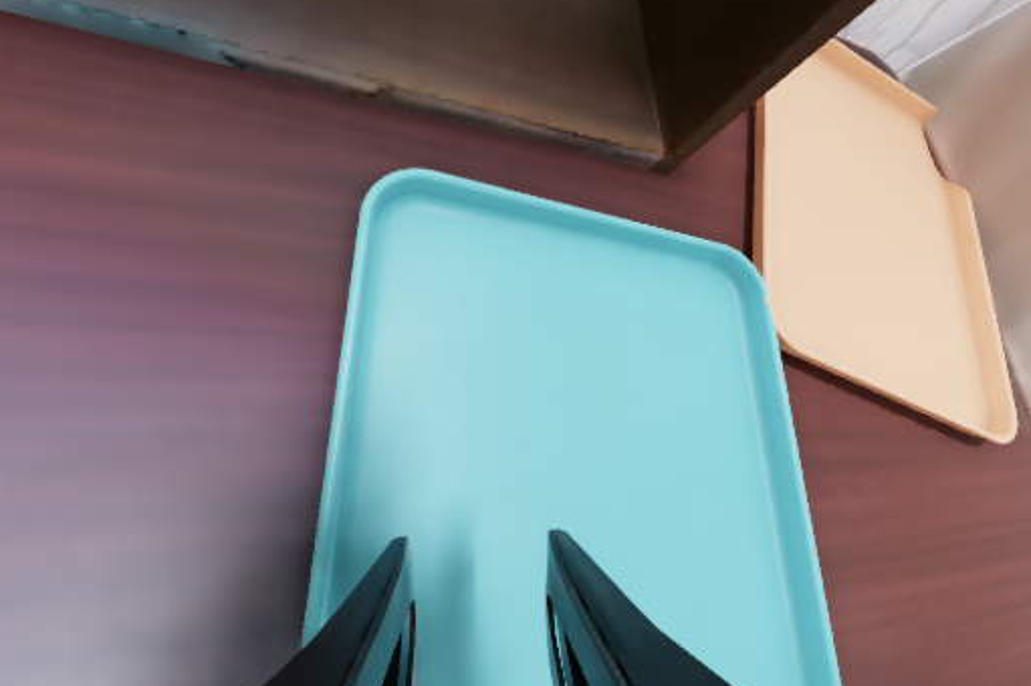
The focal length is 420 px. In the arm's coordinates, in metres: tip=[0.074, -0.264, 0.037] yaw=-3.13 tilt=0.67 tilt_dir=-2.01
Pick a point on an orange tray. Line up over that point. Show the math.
Orange tray: pixel (900, 285)
Where the gripper would land: (415, 522)
Error right in the image: about 0.345 m
Error up in the image: about 0.122 m
Image right, in the arm's axes = (cos(yaw), sin(yaw)) = (cos(-3.13), sin(-3.13)) = (-1.000, -0.012)
Image up, in the arm's axes = (-sin(yaw), cos(yaw)) = (0.012, -1.000)
Move = error right * image right + error up * image up = 0.345 * (-1.000, -0.012) + 0.122 * (0.012, -1.000) = (-0.344, -0.126) m
Goal = tip + move = (0.074, -0.264) + (-0.344, -0.126) = (-0.270, -0.390) m
Distance to move = sqrt((-0.344)^2 + (-0.126)^2) = 0.366 m
Lined up before moving (within 0.02 m)? 0.366 >= 0.02, so no
